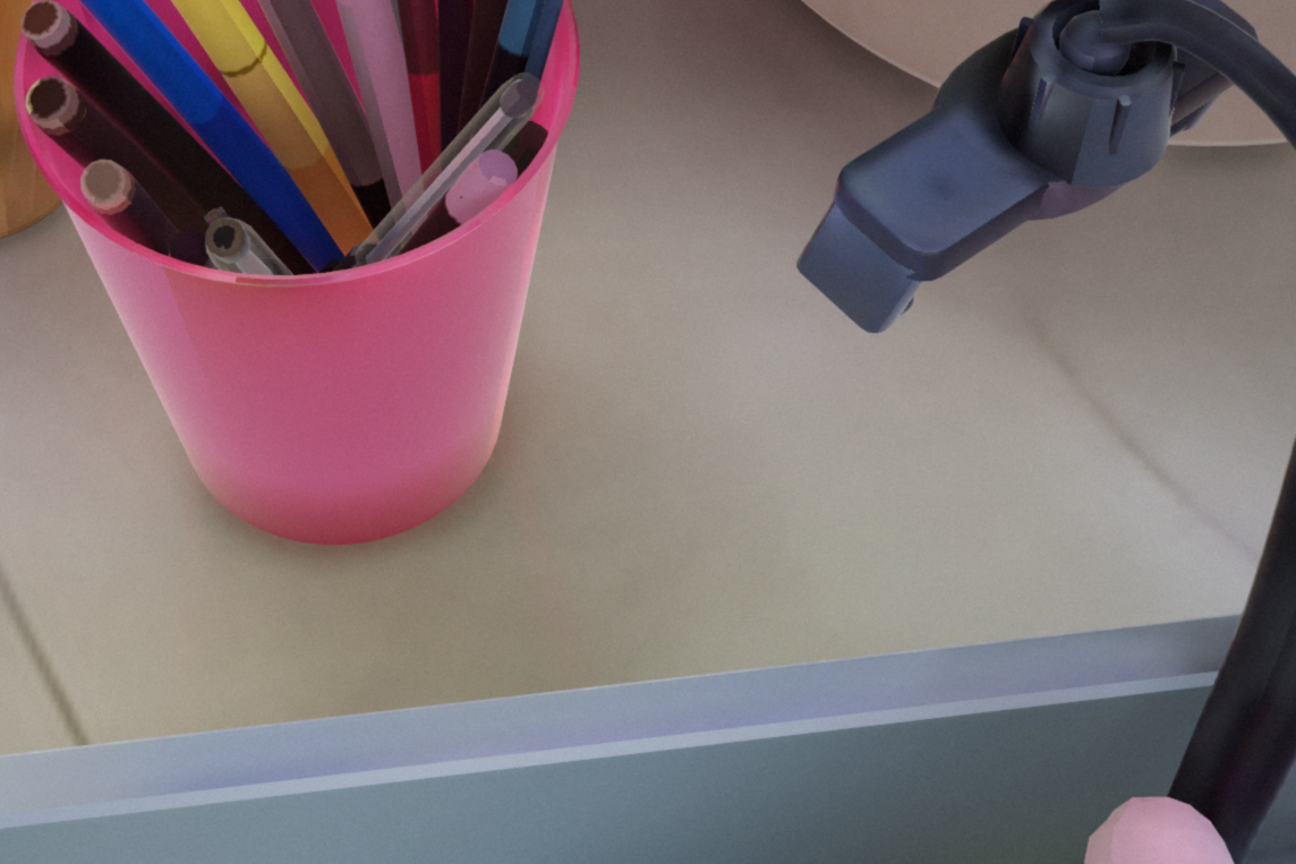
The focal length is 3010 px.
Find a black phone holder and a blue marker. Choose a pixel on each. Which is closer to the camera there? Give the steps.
Black phone holder: pixel (904, 207), depth ≈ 45.8 cm
Blue marker: pixel (224, 127), depth ≈ 67.7 cm
Compare the depths: 45.8 < 67.7
Closer to the camera: black phone holder
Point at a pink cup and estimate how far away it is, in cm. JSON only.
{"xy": [267, 377], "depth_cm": 63.0}
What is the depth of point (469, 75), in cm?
65.2
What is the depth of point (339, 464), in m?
0.67
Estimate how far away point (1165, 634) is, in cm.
50.6
